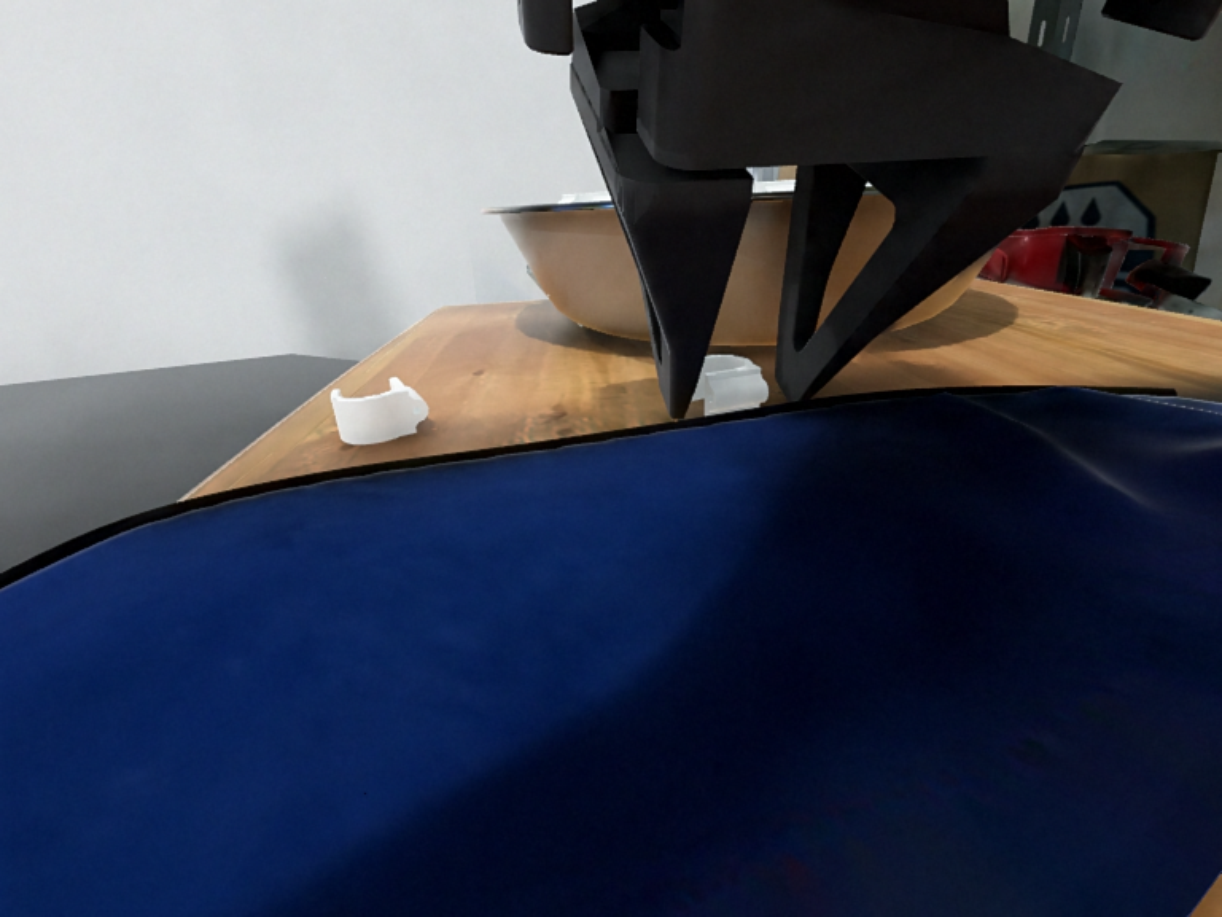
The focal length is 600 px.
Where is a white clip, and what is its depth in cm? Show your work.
Pixel: (366, 425)
Edge pixels: (337, 420), (424, 402)
Apparent size = sqrt((424 - 337)**2 + (420 - 402)**2) = 89 px
Physical size ~ 2.2 cm
Distance from the camera = focal length * physical size / apparent size = 600 * 2.2 / 89 = 14.8 cm
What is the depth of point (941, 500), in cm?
10.0
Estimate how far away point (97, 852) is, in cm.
5.1
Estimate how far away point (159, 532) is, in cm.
10.3
